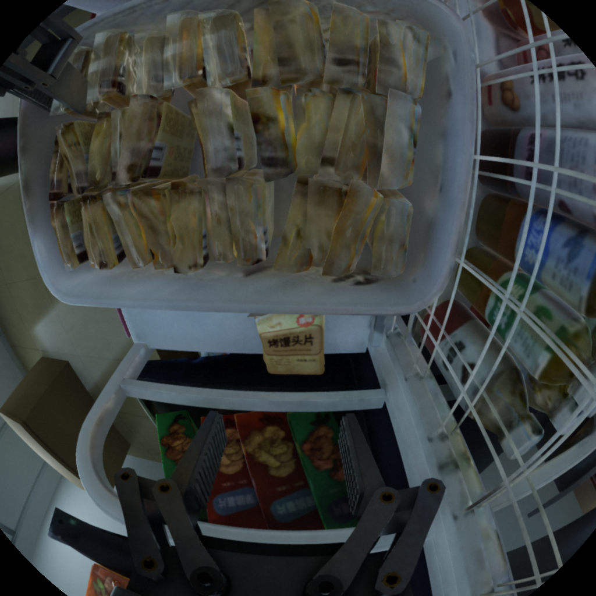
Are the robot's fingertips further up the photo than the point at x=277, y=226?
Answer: no
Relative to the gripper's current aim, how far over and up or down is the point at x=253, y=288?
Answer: 1.9 centimeters left, then 7.4 centimeters up
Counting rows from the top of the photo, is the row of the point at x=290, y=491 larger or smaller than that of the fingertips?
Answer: larger
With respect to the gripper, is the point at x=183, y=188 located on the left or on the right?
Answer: left
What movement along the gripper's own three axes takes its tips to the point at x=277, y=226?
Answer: 0.7 centimeters left, then 11.5 centimeters up, then 10.0 centimeters forward
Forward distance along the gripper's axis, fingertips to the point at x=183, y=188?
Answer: 2.4 centimeters
